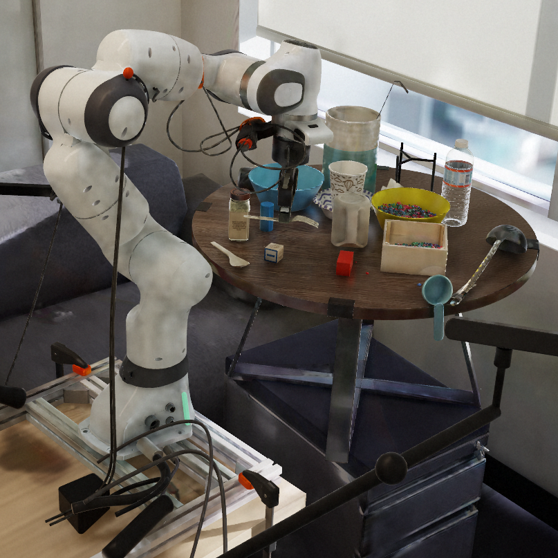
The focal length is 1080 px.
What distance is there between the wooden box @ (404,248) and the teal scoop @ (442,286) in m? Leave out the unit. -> 0.12
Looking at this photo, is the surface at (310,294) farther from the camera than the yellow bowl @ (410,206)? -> no
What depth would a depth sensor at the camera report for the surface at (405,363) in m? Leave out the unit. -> 2.71
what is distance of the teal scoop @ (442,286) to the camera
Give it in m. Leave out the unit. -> 2.12
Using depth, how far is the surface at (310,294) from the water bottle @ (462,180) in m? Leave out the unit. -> 0.50
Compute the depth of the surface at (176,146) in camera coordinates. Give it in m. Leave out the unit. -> 2.14
